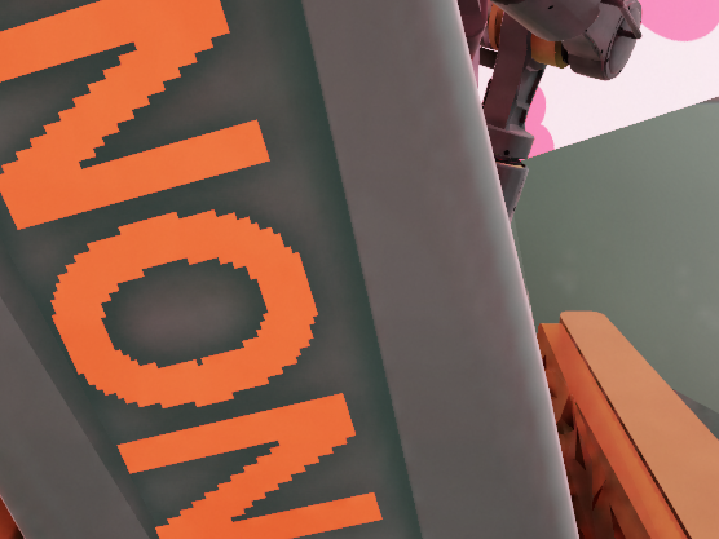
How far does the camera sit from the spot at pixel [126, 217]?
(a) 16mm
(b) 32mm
(b)
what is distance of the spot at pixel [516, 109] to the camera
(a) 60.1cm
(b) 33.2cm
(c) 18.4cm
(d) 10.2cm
(a)
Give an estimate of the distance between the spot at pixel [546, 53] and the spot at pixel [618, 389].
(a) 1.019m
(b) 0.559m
(b)
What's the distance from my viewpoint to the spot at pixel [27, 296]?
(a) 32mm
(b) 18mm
(a)
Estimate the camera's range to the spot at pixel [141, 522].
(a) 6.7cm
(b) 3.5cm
(b)
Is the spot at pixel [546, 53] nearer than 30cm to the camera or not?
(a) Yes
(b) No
(b)
